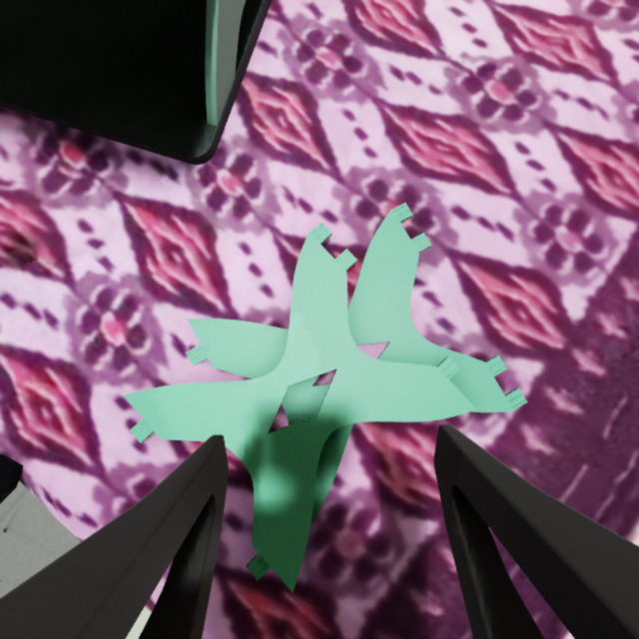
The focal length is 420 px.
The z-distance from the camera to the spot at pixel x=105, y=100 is 9.1 inches.
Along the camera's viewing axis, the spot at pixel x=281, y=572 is 7.9 inches out.
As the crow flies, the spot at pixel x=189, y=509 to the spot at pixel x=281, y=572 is 5.7 inches.
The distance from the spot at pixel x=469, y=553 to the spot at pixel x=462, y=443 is 0.9 inches.
